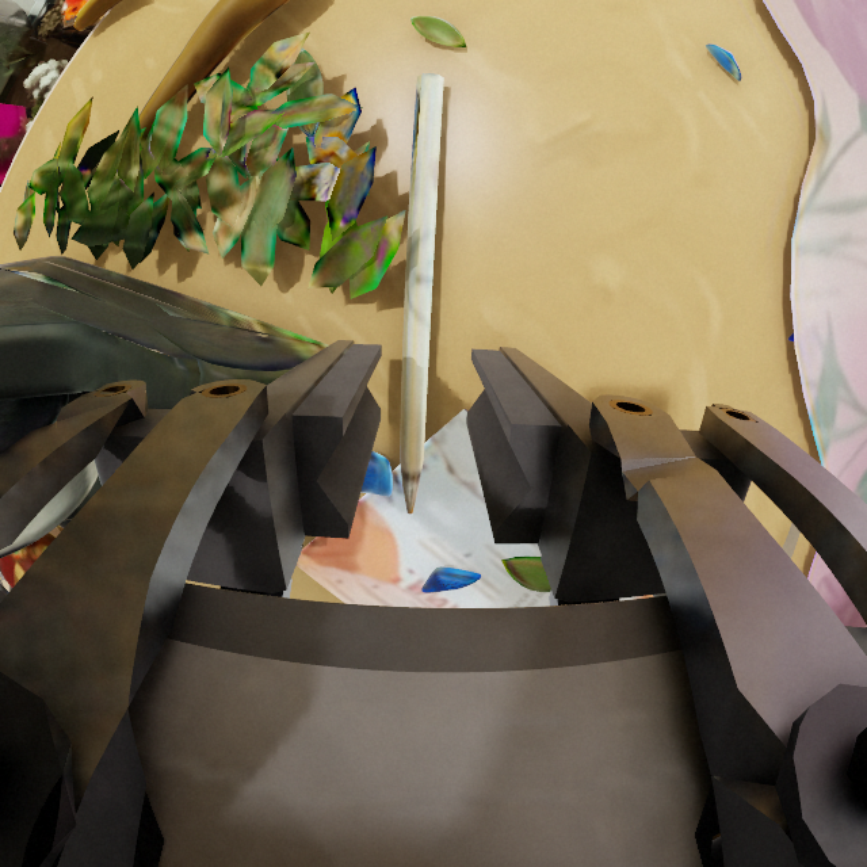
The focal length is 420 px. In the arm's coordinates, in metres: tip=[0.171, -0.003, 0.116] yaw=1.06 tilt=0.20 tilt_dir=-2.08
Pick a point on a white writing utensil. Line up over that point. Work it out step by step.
White writing utensil: at (409, 394)
Where the gripper would land: (442, 364)
Error right in the image ≈ -0.008 m
Error up in the image ≈ -0.008 m
Image right, in the arm's axes = (cos(yaw), sin(yaw)) = (cos(1.06), sin(1.06)) = (0.489, 0.872)
Image up, in the arm's axes = (-sin(yaw), cos(yaw)) = (-0.872, 0.489)
Move = error right · image right + error up · image up = -0.008 · (0.489, 0.872) + (-0.008) · (-0.872, 0.489) = (0.003, -0.011) m
Target = tip + move = (0.171, -0.003) + (0.003, -0.011) = (0.174, -0.014) m
Length of the move = √(0.003² + (-0.011)²) = 0.011 m
Lined up before moving (within 0.02 m)? 0.011 < 0.02, so yes
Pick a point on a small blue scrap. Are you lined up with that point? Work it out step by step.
Small blue scrap: at (458, 577)
Where the gripper would land: (442, 364)
Error right in the image ≈ 0.013 m
Error up in the image ≈ -0.079 m
Image right, in the arm's axes = (cos(yaw), sin(yaw)) = (cos(1.06), sin(1.06)) = (0.489, 0.872)
Image up, in the arm's axes = (-sin(yaw), cos(yaw)) = (-0.872, 0.489)
Move = error right · image right + error up · image up = 0.013 · (0.489, 0.872) + (-0.079) · (-0.872, 0.489) = (0.075, -0.027) m
Target = tip + move = (0.171, -0.003) + (0.075, -0.027) = (0.246, -0.030) m
Length of the move = √(0.075² + (-0.027)²) = 0.080 m
Lined up (within 0.02 m)? 0.080 ≥ 0.02, so no
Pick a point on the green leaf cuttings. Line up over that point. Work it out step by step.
Green leaf cuttings: at (348, 182)
Where the gripper would land: (442, 364)
Error right in the image ≈ -0.025 m
Error up in the image ≈ 0.055 m
Image right, in the arm's axes = (cos(yaw), sin(yaw)) = (cos(1.06), sin(1.06)) = (0.489, 0.872)
Image up, in the arm's axes = (-sin(yaw), cos(yaw)) = (-0.872, 0.489)
Move = error right · image right + error up · image up = -0.025 · (0.489, 0.872) + 0.055 · (-0.872, 0.489) = (-0.060, 0.005) m
Target = tip + move = (0.171, -0.003) + (-0.060, 0.005) = (0.111, 0.002) m
Length of the move = √((-0.060)² + 0.005²) = 0.060 m
Lined up before moving (within 0.02 m)? 0.060 ≥ 0.02, so no
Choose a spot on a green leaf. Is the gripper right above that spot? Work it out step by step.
Green leaf: at (432, 23)
Where the gripper would land: (442, 364)
Error right in the image ≈ -0.008 m
Error up in the image ≈ 0.117 m
Image right, in the arm's axes = (cos(yaw), sin(yaw)) = (cos(1.06), sin(1.06)) = (0.489, 0.872)
Image up, in the arm's axes = (-sin(yaw), cos(yaw)) = (-0.872, 0.489)
Move = error right · image right + error up · image up = -0.008 · (0.489, 0.872) + 0.117 · (-0.872, 0.489) = (-0.106, 0.050) m
Target = tip + move = (0.171, -0.003) + (-0.106, 0.050) = (0.065, 0.047) m
Length of the move = √((-0.106)² + 0.050²) = 0.117 m
Lined up (within 0.02 m)? 0.117 ≥ 0.02, so no
